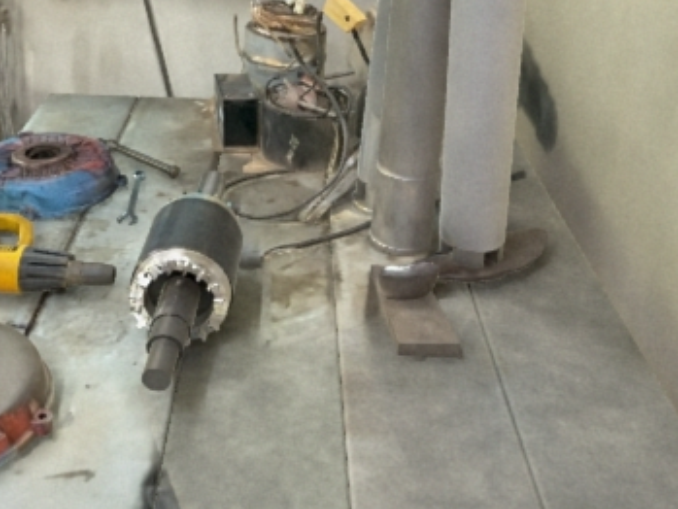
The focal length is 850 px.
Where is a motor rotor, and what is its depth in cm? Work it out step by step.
Pixel: (203, 282)
Edges: (134, 271), (234, 289)
Span in the image = √((234 − 134)² + (289 − 271)²) = 102 px
Physical span ≈ 12.0 cm
Depth = focal length × physical span ÷ span in the image = 850 × 12.0 ÷ 102 = 100.0 cm
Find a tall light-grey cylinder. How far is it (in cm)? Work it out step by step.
Pixel: (486, 131)
Edges: (447, 81), (518, 85)
Span in the image = √((518 − 447)² + (85 − 81)²) = 71 px
Physical span ≈ 8.8 cm
Depth = focal length × physical span ÷ span in the image = 850 × 8.8 ÷ 71 = 105.4 cm
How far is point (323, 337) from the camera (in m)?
1.053
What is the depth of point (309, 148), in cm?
145.8
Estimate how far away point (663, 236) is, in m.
1.271
